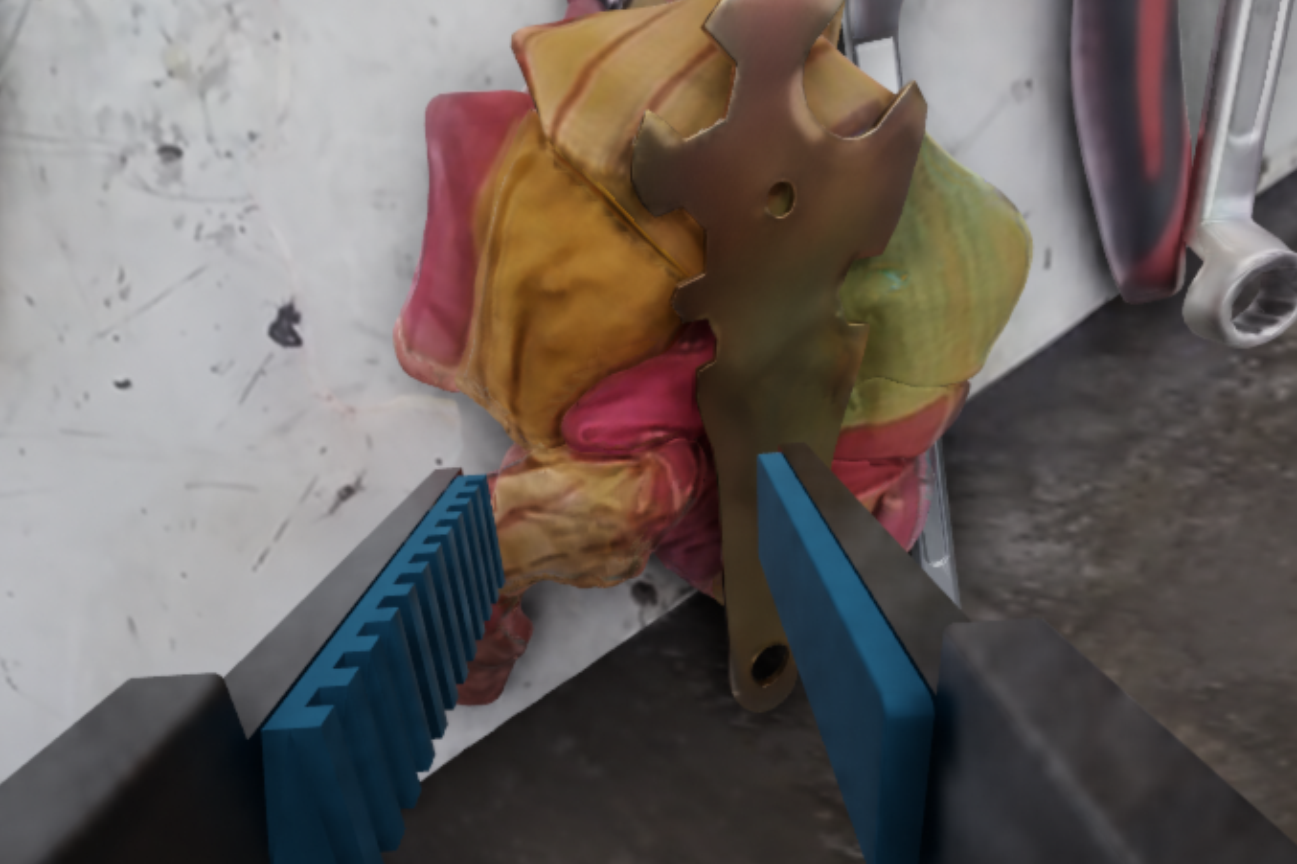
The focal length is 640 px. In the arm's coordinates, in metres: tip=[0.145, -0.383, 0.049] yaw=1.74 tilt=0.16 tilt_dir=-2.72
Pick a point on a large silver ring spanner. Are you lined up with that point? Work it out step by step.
Large silver ring spanner: at (1246, 253)
Where the gripper would land: (643, 455)
Error right in the picture ≈ 0.121 m
Error up in the picture ≈ 0.030 m
Picture right, in the arm's axes = (cos(yaw), sin(yaw)) = (cos(1.74), sin(1.74)) = (-0.168, 0.986)
Picture up, in the arm's axes = (-sin(yaw), cos(yaw)) = (-0.986, -0.168)
Move = error right · picture right + error up · picture up = 0.121 · (-0.168, 0.986) + 0.030 · (-0.986, -0.168) = (-0.050, 0.114) m
Target = tip + move = (0.145, -0.383) + (-0.050, 0.114) = (0.095, -0.269) m
Distance to move = √((-0.050)² + 0.114²) = 0.124 m
Lined up (within 0.02 m)? 0.124 ≥ 0.02, so no
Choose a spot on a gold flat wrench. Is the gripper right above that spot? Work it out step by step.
Gold flat wrench: at (799, 368)
Where the gripper would land: (643, 455)
Error right in the picture ≈ 0.033 m
Error up in the picture ≈ 0.015 m
Picture right, in the arm's axes = (cos(yaw), sin(yaw)) = (cos(1.74), sin(1.74)) = (-0.168, 0.986)
Picture up, in the arm's axes = (-sin(yaw), cos(yaw)) = (-0.986, -0.168)
Move = error right · picture right + error up · picture up = 0.033 · (-0.168, 0.986) + 0.015 · (-0.986, -0.168) = (-0.020, 0.030) m
Target = tip + move = (0.145, -0.383) + (-0.020, 0.030) = (0.125, -0.353) m
Distance to move = √((-0.020)² + 0.030²) = 0.036 m
Lined up (within 0.02 m)? 0.036 ≥ 0.02, so no
